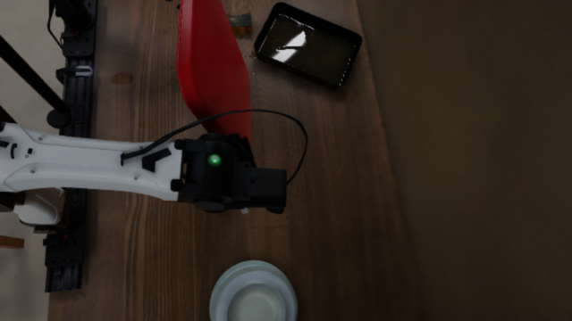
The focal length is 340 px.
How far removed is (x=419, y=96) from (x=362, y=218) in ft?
1.032

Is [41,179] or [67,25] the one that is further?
[67,25]

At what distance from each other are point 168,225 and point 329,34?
67.9 centimetres

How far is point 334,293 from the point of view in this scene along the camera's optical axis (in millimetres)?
774

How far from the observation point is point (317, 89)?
0.937 m

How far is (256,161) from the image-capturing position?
0.850 m

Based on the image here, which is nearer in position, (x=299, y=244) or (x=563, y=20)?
(x=563, y=20)

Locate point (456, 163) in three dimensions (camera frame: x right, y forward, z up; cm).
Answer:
(32.3, 65.0, -0.6)

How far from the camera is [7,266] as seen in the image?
1361mm

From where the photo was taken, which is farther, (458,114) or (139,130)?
(139,130)

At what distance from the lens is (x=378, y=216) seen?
845 mm

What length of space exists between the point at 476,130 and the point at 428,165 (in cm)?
16.4

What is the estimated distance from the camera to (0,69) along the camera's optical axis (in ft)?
5.293

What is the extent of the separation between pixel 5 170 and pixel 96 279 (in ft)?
1.592

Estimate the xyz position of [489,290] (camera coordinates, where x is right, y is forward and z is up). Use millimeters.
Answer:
(350, 589, -224)

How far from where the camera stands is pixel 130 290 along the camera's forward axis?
72.5cm

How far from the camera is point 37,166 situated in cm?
33.6
